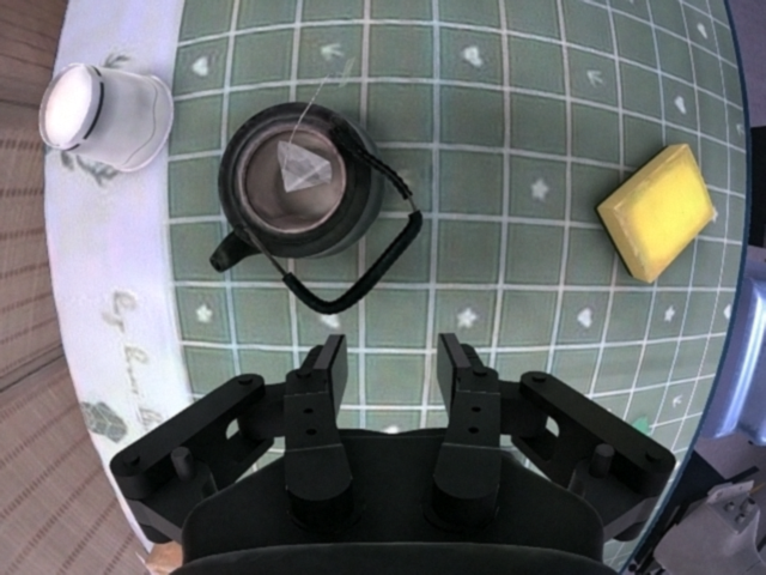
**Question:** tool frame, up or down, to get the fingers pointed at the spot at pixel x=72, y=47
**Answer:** Up

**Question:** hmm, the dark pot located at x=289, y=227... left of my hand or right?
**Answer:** Left

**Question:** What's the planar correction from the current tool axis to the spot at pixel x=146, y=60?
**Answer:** Left by 7.6 inches, then up by 7.6 inches

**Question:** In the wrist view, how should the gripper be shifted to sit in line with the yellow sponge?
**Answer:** Right by 7.3 inches, then up by 3.1 inches

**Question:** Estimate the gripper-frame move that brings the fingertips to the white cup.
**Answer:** Left by 6.7 inches, then up by 4.9 inches, then forward by 2.3 inches

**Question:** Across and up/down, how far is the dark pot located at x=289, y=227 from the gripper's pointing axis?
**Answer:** Left by 2.2 inches, then up by 2.1 inches

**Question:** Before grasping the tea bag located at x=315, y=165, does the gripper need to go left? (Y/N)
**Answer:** Y

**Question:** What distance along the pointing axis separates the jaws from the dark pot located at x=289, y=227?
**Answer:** Roughly 2.0 inches

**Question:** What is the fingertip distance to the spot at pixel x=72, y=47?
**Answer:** Roughly 15.4 inches

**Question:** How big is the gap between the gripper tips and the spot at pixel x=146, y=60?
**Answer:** Roughly 11.4 inches

